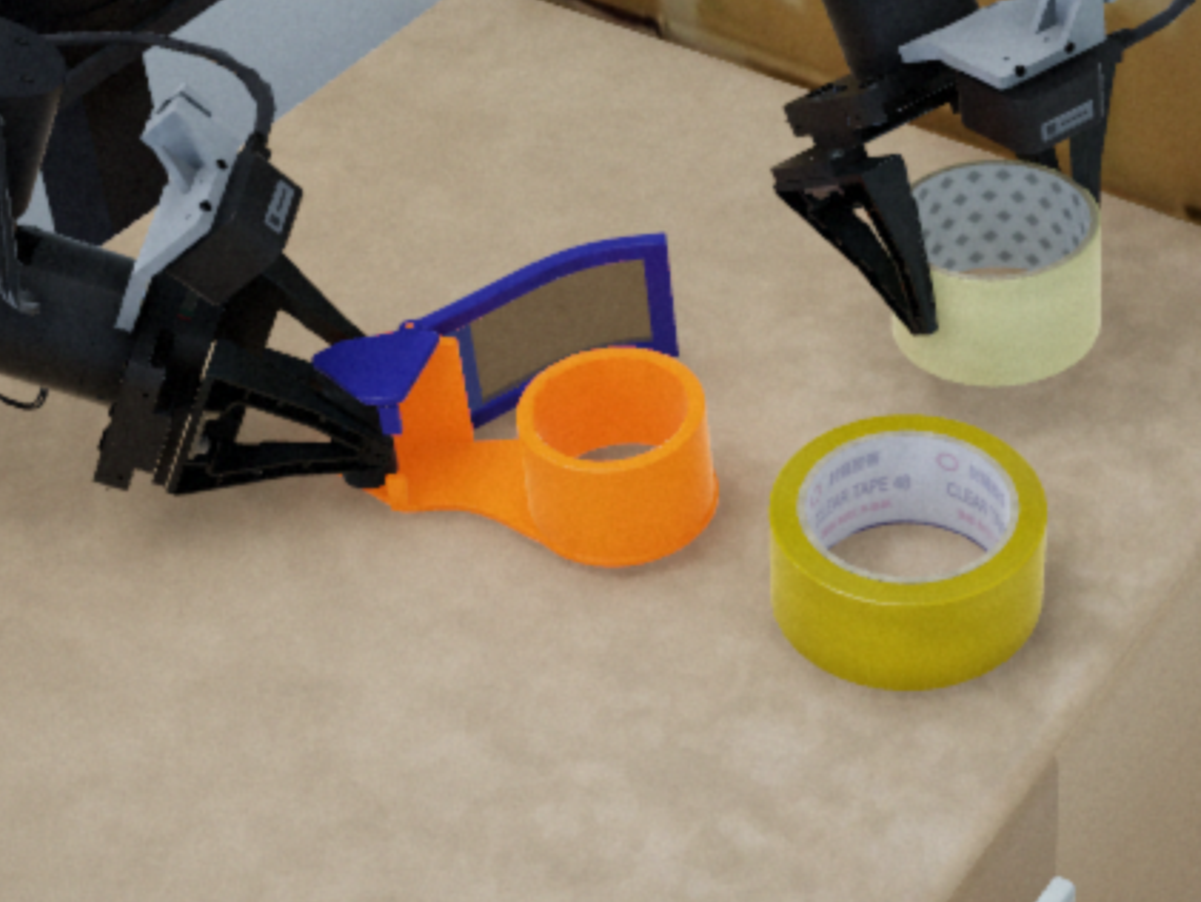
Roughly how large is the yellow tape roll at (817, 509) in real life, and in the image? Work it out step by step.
Actual size ≈ 10.0 cm
Edge pixels: (770, 552), (1044, 552)
Size in pixels = 1044 - 770 = 274 px
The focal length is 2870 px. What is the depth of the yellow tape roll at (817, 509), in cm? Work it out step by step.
Distance = focal length × actual size / size in pixels = 2870 × 10.0 / 274 = 104.7 cm
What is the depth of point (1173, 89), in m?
1.253
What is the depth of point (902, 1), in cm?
109.9
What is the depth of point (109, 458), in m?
1.063
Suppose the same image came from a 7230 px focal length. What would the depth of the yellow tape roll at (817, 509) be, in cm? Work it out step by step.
Distance = focal length × actual size / size in pixels = 7230 × 10.0 / 274 = 263.9 cm
